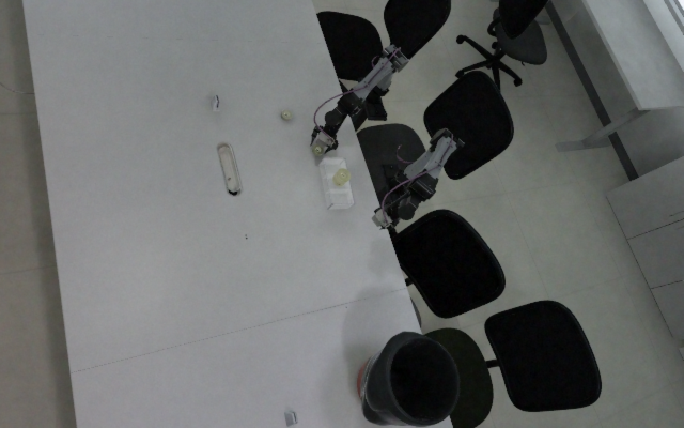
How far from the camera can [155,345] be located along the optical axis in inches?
60.97

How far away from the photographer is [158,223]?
1.695m

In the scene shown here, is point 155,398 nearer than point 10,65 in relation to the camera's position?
Yes

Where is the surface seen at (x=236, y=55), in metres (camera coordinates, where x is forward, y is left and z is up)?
(2.093, 0.454, 0.685)

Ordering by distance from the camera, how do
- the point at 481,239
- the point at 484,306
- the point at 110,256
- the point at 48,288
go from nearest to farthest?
the point at 110,256 < the point at 481,239 < the point at 48,288 < the point at 484,306

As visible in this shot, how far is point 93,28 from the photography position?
6.146ft

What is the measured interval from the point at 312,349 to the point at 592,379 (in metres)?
1.154

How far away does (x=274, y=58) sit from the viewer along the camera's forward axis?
7.108 feet

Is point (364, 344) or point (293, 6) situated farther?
point (293, 6)

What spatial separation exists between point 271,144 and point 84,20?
0.850 m

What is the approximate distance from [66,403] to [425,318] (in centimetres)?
185.6

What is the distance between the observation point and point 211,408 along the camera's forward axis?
1544 mm

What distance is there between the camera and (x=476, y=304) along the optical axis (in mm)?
2066

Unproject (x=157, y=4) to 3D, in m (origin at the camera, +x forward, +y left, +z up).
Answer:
(2.029, 0.772, 0.874)

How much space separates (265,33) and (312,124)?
19.21 inches

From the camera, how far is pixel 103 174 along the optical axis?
1682 millimetres

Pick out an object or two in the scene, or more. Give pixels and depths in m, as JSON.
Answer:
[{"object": "large black container", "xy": [413, 390], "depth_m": 1.772}, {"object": "clear box", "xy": [327, 202], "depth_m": 1.978}, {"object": "cable slot cover", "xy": [230, 164], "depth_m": 1.906}, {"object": "office chair", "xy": [558, 350], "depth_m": 2.086}]

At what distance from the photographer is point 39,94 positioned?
5.568ft
